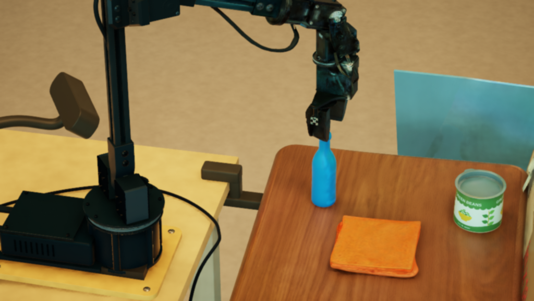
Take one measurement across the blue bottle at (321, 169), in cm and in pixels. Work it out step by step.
Actual size ≈ 3.2 cm
Endpoints: (311, 169), (336, 169)
Size in pixels = 336 − 311 = 25 px
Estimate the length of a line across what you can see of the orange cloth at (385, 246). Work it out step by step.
Actual size ≈ 10.2 cm
Endpoints: (334, 243), (416, 249)
Size in pixels = √((416 − 334)² + (249 − 243)²) = 82 px
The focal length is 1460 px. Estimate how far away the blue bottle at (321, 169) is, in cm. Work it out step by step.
Depth = focal length × actual size ÷ size in pixels = 1460 × 3.2 ÷ 25 = 186.9 cm
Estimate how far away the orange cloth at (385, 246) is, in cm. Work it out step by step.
Depth = focal length × actual size ÷ size in pixels = 1460 × 10.2 ÷ 82 = 181.6 cm
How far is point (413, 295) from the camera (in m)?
1.78
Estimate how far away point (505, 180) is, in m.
1.98
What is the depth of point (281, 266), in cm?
183.1
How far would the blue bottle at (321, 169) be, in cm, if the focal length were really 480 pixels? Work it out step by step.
Depth = focal length × actual size ÷ size in pixels = 480 × 3.2 ÷ 25 = 61.4 cm
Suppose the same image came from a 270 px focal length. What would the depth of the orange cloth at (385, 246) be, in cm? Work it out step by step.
Depth = focal length × actual size ÷ size in pixels = 270 × 10.2 ÷ 82 = 33.6 cm
